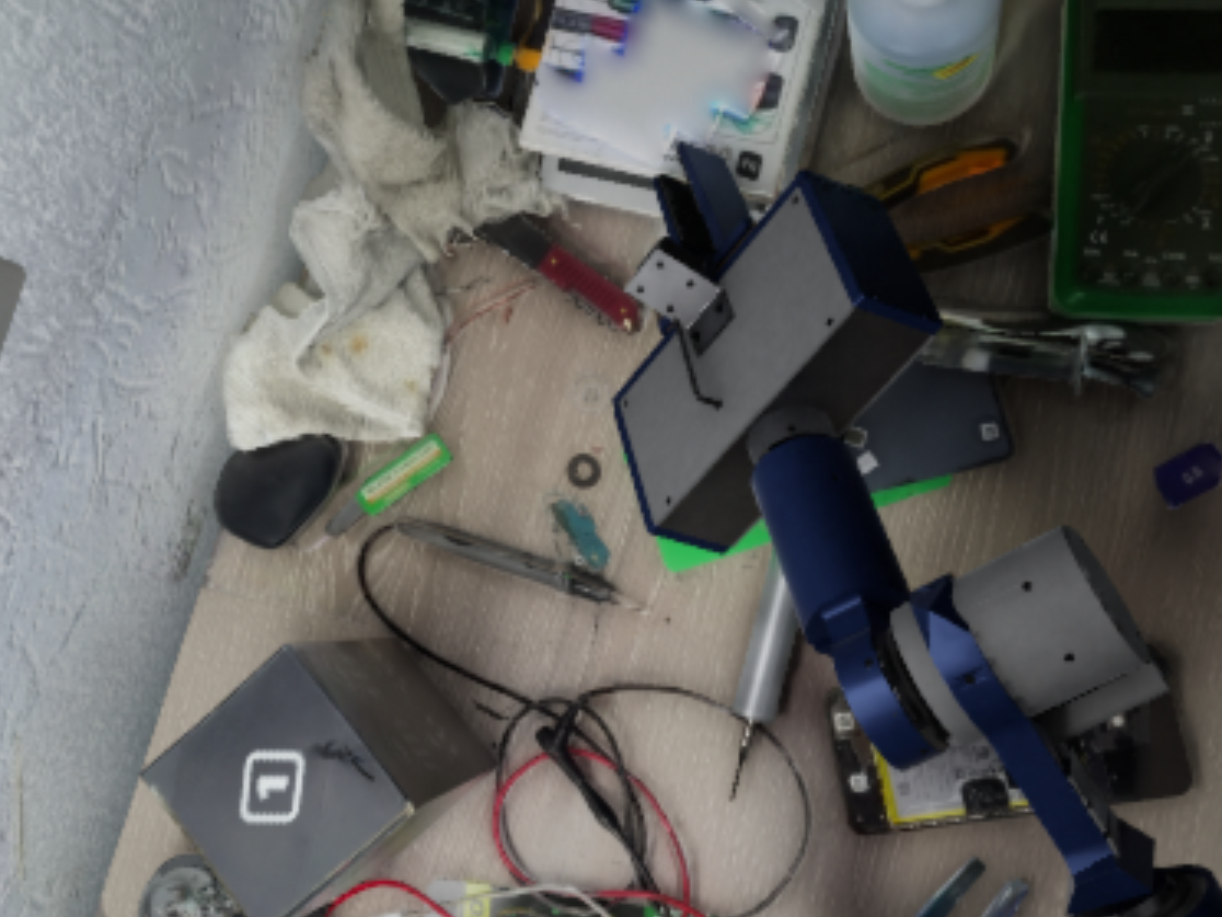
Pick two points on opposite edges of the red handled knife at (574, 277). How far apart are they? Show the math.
Physical span ≈ 10.3 cm
Endpoints: (482, 227), (643, 315)
Span in the image = √((643 − 482)² + (315 − 227)²) = 183 px
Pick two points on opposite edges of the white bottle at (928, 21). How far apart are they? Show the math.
Physical span ≈ 6.7 cm
Endpoints: (848, 21), (998, 21)
Span in the image = 998 − 848 = 150 px
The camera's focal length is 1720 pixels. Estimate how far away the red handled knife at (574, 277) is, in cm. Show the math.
Distance from the camera = focal length × physical span / span in the image = 1720 × 10.3 / 183 = 96.8 cm
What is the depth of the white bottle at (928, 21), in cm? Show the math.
Distance from the camera = focal length × physical span / span in the image = 1720 × 6.7 / 150 = 76.8 cm
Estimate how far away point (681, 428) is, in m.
0.766
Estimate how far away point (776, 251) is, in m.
0.739
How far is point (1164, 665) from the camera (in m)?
0.836
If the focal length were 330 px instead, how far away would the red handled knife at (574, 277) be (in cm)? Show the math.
Distance from the camera = focal length × physical span / span in the image = 330 × 10.3 / 183 = 18.6 cm
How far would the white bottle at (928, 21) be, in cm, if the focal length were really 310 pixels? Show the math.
Distance from the camera = focal length × physical span / span in the image = 310 × 6.7 / 150 = 13.8 cm
